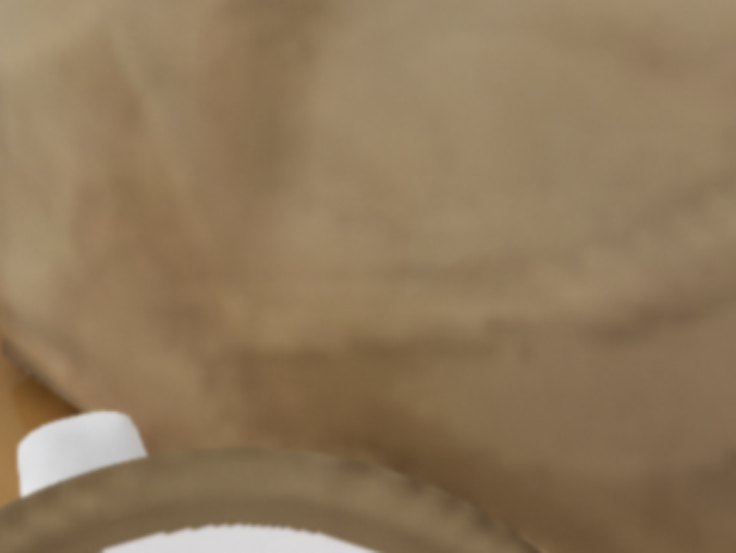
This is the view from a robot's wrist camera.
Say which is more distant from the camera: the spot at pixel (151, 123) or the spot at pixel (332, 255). spot at pixel (151, 123)
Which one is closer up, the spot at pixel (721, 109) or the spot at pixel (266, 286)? spot at pixel (721, 109)
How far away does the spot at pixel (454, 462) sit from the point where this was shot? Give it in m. 0.166
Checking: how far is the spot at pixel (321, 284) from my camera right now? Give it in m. 0.166
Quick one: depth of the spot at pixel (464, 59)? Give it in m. 0.139
